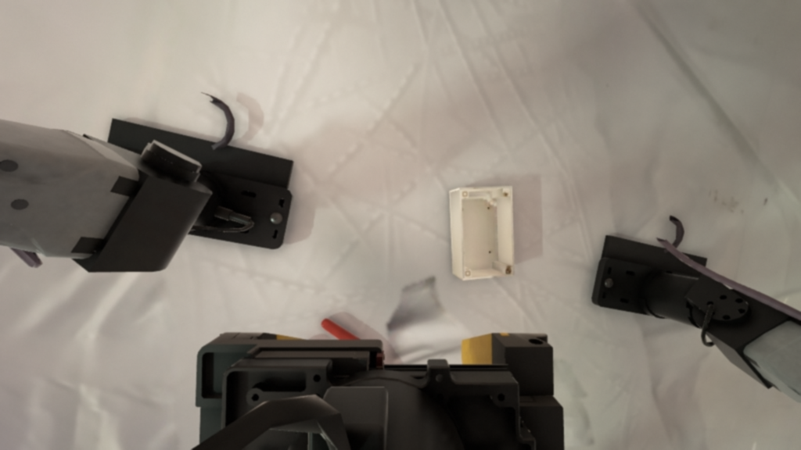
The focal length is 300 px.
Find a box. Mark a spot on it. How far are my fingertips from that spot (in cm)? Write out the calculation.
Where the fingertips would meet: at (389, 353), depth ~ 19.5 cm
Box: at (493, 210), depth ~ 39.6 cm
Forward = object depth - fingertip depth = 39.6 - 19.5 = 20.1 cm
Right of the fingertips ~ 13.0 cm
Down from the fingertips ~ -10.3 cm
Straight-line distance = sqrt(forward**2 + right**2 + down**2) = sqrt(20.1**2 + 13.0**2 + (-10.3)**2) = 26.1 cm
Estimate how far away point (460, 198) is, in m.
0.35
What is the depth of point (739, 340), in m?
0.30
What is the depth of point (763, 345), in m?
0.29
